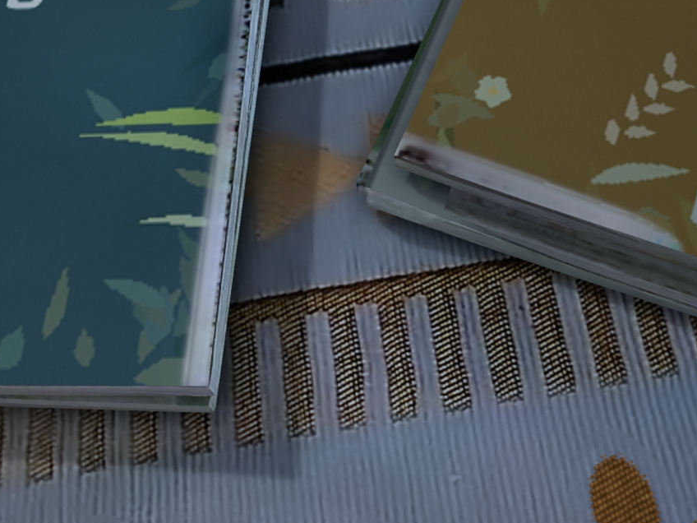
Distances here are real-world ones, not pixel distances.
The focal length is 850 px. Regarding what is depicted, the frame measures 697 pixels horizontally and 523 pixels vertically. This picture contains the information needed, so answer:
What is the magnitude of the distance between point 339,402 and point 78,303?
0.056 metres

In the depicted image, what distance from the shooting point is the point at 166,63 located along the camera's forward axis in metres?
0.191

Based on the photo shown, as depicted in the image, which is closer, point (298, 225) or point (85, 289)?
point (85, 289)

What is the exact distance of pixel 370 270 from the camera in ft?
0.617

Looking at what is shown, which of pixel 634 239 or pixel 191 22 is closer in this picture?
pixel 634 239

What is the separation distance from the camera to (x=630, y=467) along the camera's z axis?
0.167m

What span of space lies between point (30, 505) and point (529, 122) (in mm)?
129

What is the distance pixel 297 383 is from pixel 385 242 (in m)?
0.037

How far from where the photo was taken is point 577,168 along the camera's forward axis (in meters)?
0.175

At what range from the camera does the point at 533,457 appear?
0.169m

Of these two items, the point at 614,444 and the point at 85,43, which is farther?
the point at 85,43

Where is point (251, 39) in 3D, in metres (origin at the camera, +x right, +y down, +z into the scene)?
(-0.022, -0.051, 0.194)

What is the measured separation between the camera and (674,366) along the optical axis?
0.174m

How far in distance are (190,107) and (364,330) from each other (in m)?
0.061

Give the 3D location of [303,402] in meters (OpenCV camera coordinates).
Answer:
(-0.009, 0.029, 0.177)

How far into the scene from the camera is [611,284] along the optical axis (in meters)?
0.179

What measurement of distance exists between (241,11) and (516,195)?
7.6 centimetres

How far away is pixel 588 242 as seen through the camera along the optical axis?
0.579ft

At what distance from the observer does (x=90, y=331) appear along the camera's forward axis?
0.546 ft

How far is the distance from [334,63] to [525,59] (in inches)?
1.94

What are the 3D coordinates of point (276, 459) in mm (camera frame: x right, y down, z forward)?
(-14, 40, 173)
